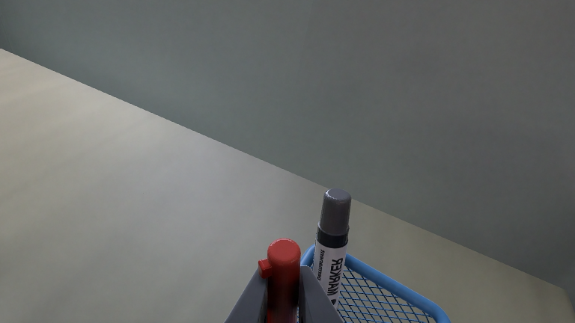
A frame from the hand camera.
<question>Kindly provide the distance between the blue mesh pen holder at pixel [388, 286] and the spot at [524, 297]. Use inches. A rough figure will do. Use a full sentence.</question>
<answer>The blue mesh pen holder at pixel [388, 286] and the spot at [524, 297] are 9 inches apart.</answer>
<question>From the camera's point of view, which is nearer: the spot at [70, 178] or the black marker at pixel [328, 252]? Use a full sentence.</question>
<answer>Depth-wise, of the spot at [70, 178] and the black marker at pixel [328, 252], the nearer is the black marker at pixel [328, 252].</answer>
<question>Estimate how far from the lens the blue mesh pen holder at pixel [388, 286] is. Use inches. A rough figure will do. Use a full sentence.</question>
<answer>Relative to the camera, the blue mesh pen holder at pixel [388, 286] sits at a depth of 6 inches.</answer>
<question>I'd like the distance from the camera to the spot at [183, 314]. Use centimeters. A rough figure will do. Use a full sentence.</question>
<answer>The estimated depth of the spot at [183, 314] from the camera is 22 centimeters.</answer>
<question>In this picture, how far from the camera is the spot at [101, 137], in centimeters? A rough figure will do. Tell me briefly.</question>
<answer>The depth of the spot at [101, 137] is 36 centimeters.</answer>
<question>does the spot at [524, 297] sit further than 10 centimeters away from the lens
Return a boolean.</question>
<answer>true</answer>
